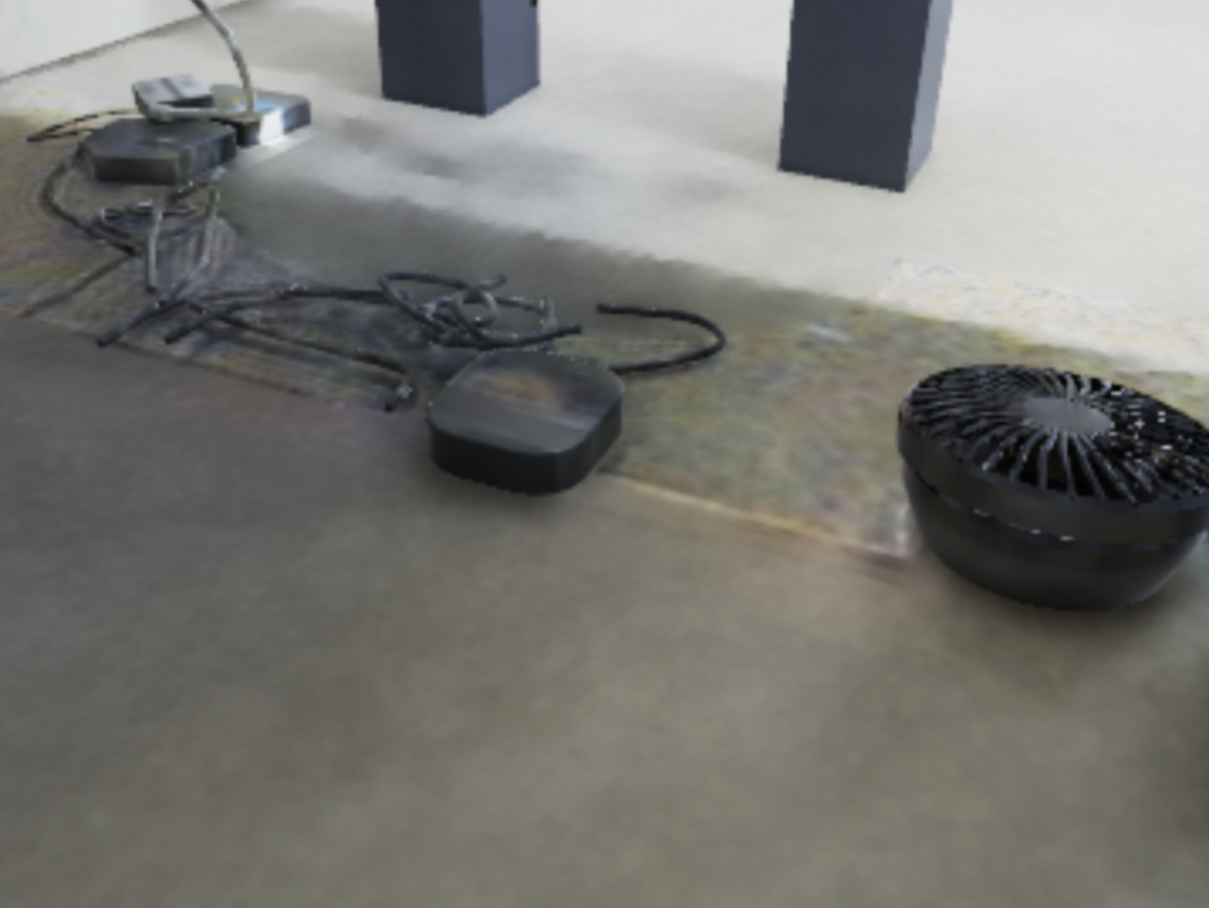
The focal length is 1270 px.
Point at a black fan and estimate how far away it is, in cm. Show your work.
Location: (1129, 504)
Endpoints: (898, 450), (1208, 528)
Size in pixels = √((1208 − 898)² + (528 − 450)²) = 320 px
True size ≈ 18.4 cm
Distance = focal length × true size / size in pixels = 1270 × 18.4 / 320 = 73.0 cm
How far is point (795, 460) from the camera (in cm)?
90.0
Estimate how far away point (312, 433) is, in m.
0.902
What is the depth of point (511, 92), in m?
1.532
